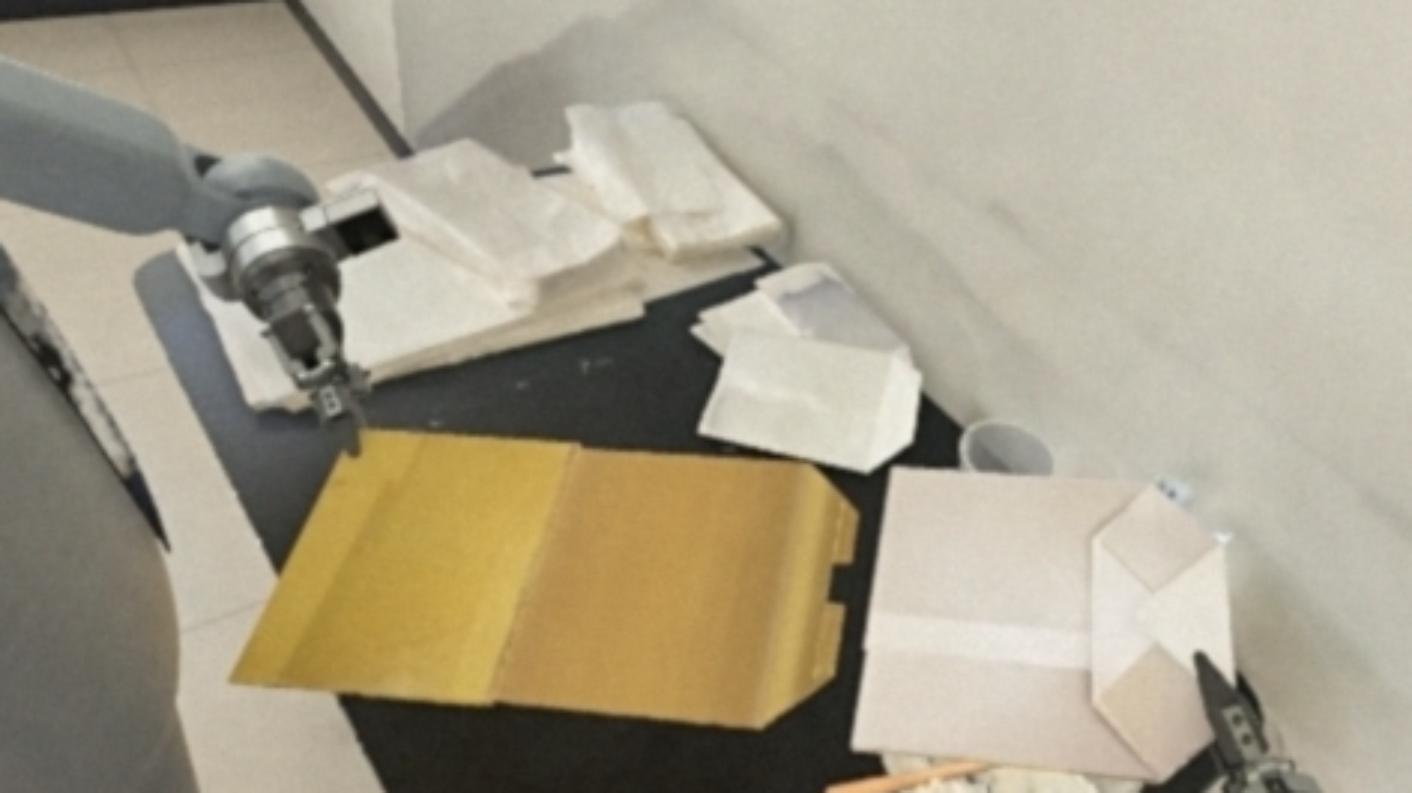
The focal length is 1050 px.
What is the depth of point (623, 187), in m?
1.23
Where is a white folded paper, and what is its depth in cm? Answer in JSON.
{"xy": [839, 426], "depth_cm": 100.7}
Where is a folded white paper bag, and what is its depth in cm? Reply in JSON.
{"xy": [1057, 659], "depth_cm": 57.6}
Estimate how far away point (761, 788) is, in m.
0.74
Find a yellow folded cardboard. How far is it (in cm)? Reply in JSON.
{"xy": [656, 588], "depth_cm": 62.8}
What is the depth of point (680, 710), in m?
0.58
